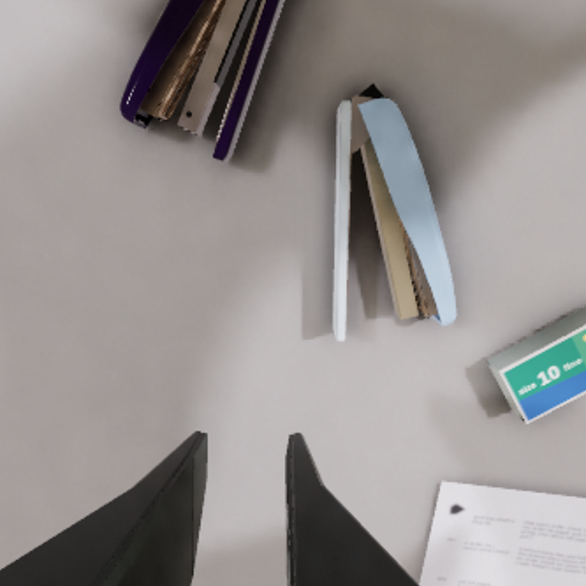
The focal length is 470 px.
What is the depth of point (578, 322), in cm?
19.3
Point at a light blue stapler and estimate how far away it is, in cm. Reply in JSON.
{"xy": [366, 117], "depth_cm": 16.8}
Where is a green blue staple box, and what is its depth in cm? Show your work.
Position in the image: (565, 370)
Opposite edges: (546, 327), (582, 395)
Apparent span = sqrt((582 - 546)^2 + (395 - 327)^2) = 77 px
Physical span ≈ 3.0 cm
Depth = focal length * physical span / apparent span = 470 * 3.0 / 77 = 18.3 cm
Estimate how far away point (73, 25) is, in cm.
17.7
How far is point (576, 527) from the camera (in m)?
0.22
